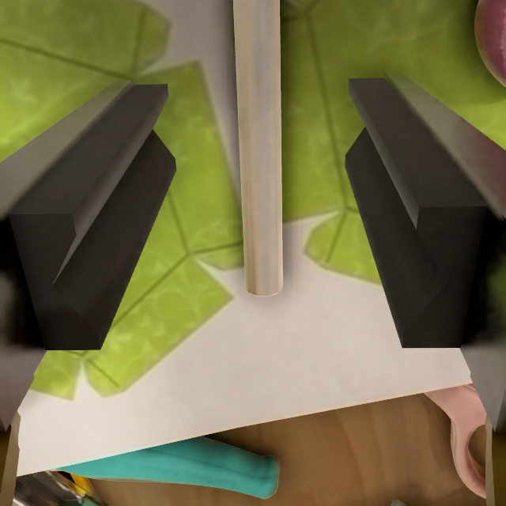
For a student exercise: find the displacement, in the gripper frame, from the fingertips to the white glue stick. Move the gripper 0 mm left, 7 mm down and 11 mm forward.
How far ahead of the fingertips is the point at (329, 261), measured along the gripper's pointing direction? I'd say 19 mm.
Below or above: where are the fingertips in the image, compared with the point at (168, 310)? The fingertips appear above the point at (168, 310) in the image.
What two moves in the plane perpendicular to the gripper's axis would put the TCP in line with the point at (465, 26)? The in-plane displacement from the gripper axis to the point at (465, 26) amounts to 49 mm right and 19 mm up.
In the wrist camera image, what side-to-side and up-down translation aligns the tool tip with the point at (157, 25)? 27 mm left and 18 mm up to line up with the point at (157, 25).
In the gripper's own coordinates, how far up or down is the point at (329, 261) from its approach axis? The up/down move of the end effector in its own frame that lines it up with the point at (329, 261) is 46 mm down.
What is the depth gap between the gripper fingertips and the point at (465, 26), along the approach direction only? 21 mm more.
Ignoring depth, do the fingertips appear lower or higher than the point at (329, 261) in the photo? The fingertips are higher in the photo.
